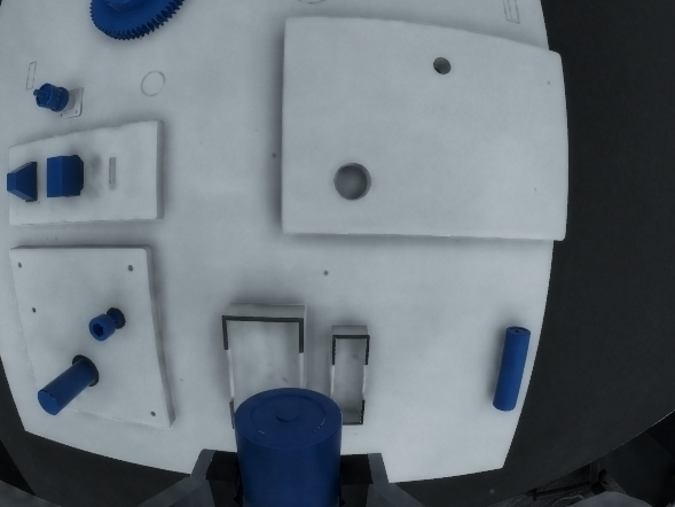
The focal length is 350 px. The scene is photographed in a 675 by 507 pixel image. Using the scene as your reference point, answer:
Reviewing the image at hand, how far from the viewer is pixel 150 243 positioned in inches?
6.70

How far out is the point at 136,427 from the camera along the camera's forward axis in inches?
7.41

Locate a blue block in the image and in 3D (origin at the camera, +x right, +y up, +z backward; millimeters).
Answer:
[16, 185], at (-175, 39, -135)

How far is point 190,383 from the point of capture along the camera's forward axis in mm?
184

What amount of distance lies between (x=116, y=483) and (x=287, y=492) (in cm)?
23.6

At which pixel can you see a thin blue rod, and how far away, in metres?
(516, 369), 0.176 metres

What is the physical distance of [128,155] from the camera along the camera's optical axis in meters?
0.154

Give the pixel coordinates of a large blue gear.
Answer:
(120,9)

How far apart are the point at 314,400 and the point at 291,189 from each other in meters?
0.091

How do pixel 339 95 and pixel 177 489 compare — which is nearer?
pixel 177 489

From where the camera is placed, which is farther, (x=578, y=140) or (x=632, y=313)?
(x=632, y=313)

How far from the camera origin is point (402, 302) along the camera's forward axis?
18.2 centimetres

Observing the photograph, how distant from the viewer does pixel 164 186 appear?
0.166m

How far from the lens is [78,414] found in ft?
0.609

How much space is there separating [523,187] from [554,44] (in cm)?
10.9

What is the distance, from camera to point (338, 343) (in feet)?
0.594

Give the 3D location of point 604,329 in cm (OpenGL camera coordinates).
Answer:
(19.4, -5.3, -20.2)

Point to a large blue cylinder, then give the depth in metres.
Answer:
(282, 455), 0.083 metres

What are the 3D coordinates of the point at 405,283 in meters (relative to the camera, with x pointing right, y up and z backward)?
(0.035, -0.016, -0.180)

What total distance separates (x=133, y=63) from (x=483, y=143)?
0.189m

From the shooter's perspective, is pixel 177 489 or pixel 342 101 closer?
pixel 177 489
